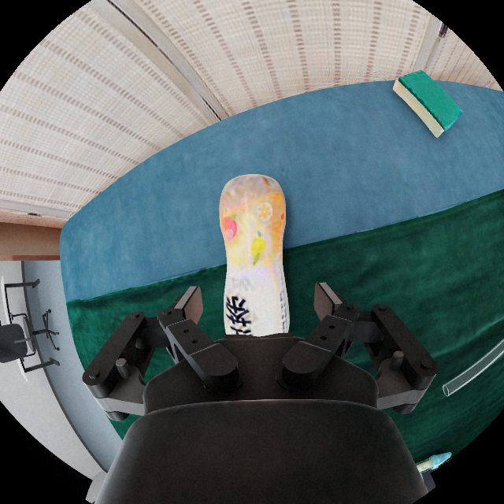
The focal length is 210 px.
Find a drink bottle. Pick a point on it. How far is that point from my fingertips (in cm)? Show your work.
Where the fingertips would meet: pixel (258, 294), depth ≈ 15.4 cm
Drink bottle: pixel (255, 276), depth ≈ 17.1 cm
Forward = object depth − fingertip depth = 17.1 − 15.4 = 1.7 cm
Right of the fingertips ≈ -0.2 cm
Down from the fingertips ≈ -1.2 cm
Straight-line distance = √(forward² + right² + down²) = √(1.7² + (-0.2)² + (-1.2)²) = 2.1 cm
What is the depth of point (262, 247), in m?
0.17
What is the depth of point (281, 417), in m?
0.02
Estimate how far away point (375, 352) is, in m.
0.09
